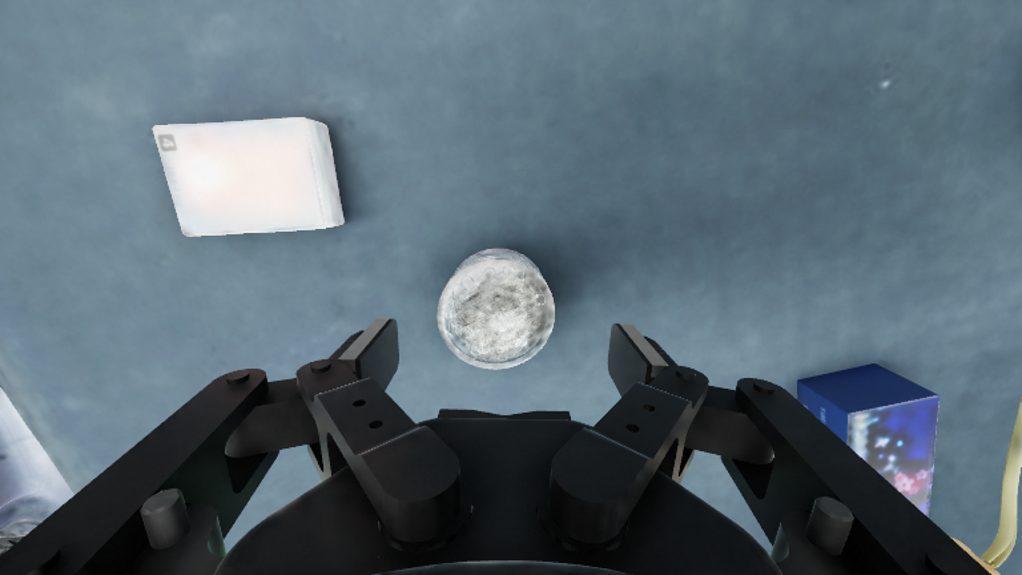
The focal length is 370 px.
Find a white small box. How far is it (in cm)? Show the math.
Location: (234, 188)
Edge pixels: (245, 121), (252, 232)
Apparent size = sqrt((252 - 245)^2 + (232 - 121)^2) = 111 px
Real size ≈ 5.2 cm
Depth = focal length * real size / apparent size = 370 * 5.2 / 111 = 17.3 cm
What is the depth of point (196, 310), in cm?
22.0
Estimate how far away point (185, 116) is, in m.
0.191
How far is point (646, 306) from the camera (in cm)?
22.5
